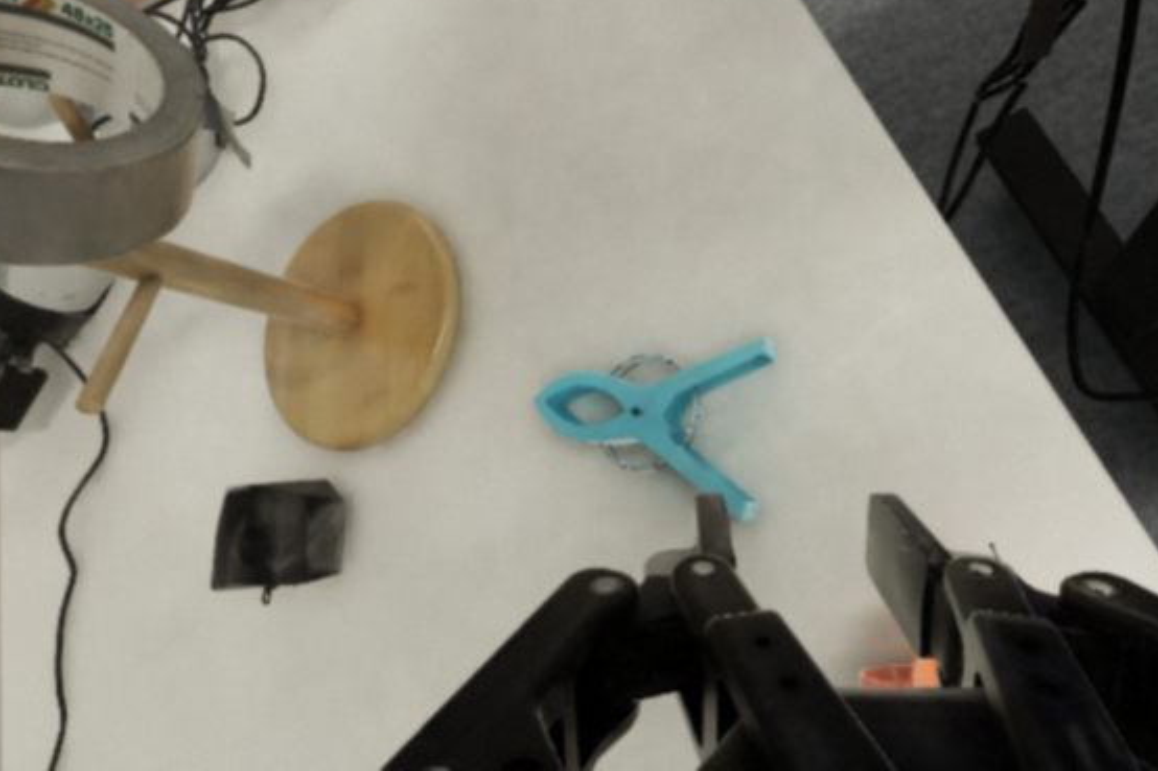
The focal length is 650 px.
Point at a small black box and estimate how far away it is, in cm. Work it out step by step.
Position in the image: (299, 540)
Endpoints: (278, 482), (278, 586)
Apparent span = 586 - 482 = 104 px
Actual span: about 5.6 cm
Depth = focal length * actual span / apparent span = 650 * 5.6 / 104 = 35.0 cm
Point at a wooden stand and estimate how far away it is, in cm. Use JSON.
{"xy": [366, 310], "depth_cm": 40.8}
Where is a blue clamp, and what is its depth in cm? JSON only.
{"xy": [659, 408], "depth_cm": 30.2}
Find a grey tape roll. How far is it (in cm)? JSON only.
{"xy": [40, 9], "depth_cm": 24.0}
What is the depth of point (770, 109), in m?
0.333
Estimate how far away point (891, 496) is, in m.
0.162
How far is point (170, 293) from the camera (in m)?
0.527
